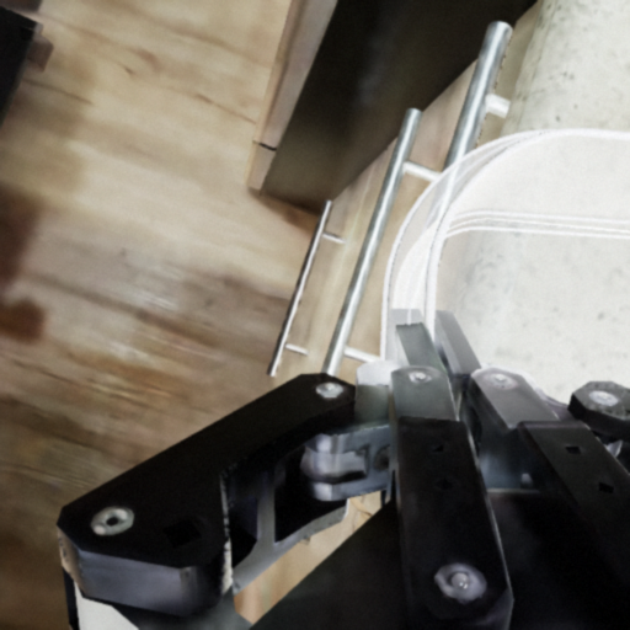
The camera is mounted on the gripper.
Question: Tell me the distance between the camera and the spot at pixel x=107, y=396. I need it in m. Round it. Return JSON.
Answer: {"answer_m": 1.03}

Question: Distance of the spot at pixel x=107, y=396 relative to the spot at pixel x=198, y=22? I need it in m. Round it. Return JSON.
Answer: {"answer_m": 0.62}

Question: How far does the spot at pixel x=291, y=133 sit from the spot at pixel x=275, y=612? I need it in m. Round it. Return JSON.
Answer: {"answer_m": 0.70}

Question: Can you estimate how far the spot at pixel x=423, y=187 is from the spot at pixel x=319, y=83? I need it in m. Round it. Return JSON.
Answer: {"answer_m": 0.17}

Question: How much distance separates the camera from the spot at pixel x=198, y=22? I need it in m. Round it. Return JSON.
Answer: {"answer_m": 1.07}

